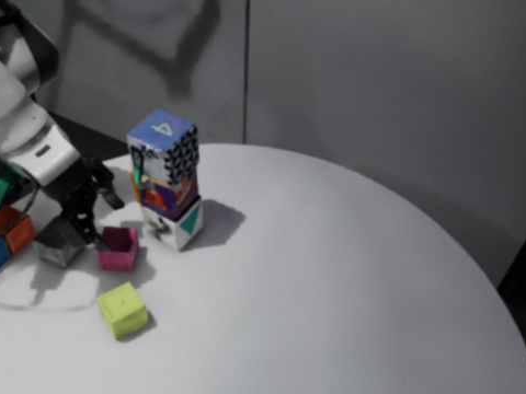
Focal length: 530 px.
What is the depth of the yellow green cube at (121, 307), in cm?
83.4
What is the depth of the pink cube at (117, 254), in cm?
88.7
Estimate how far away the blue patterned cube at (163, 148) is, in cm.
83.2
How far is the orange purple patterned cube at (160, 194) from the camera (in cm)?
88.9
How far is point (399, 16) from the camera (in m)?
1.355
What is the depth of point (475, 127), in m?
1.455
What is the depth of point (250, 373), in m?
0.794
